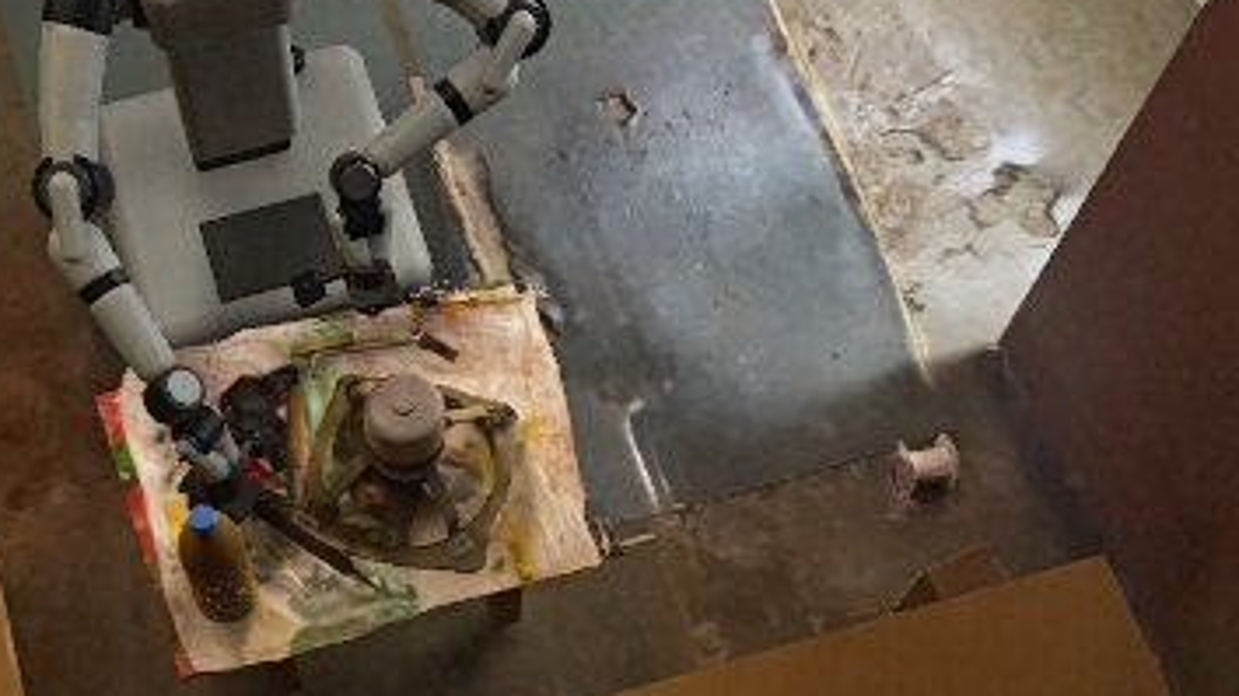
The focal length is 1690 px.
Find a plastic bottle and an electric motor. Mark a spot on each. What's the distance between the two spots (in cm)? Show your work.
Plastic bottle: at (225, 578), depth: about 213.8 cm
Electric motor: at (369, 445), depth: about 223.1 cm
Difference in the image plane: about 25.1 cm
Depth difference = 223.1 - 213.8 = 9.3 cm
Total distance = sqrt(difference in the image plane^2 + depth difference^2) = sqrt(25.1^2 + 9.3^2) = 26.8 cm
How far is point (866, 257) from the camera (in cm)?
281.9
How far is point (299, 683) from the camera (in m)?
2.55
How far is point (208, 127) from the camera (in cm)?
240.8
